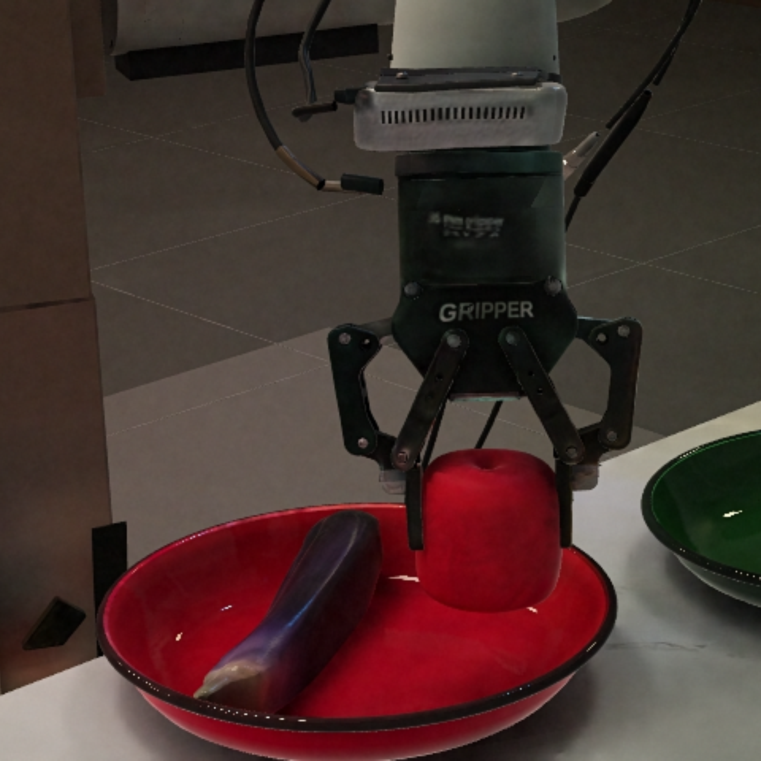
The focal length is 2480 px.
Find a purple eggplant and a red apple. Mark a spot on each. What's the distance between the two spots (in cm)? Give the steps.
Purple eggplant: at (292, 622), depth ≈ 114.8 cm
Red apple: at (474, 527), depth ≈ 109.5 cm
Gap across the image ≈ 9.3 cm
Depth gap = 114.8 - 109.5 = 5.3 cm
Total distance = √(gap across the image² + depth gap²) = √(9.3² + 5.3²) = 10.7 cm
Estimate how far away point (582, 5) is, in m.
1.512
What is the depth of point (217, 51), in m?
1.462
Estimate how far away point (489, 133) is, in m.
1.014
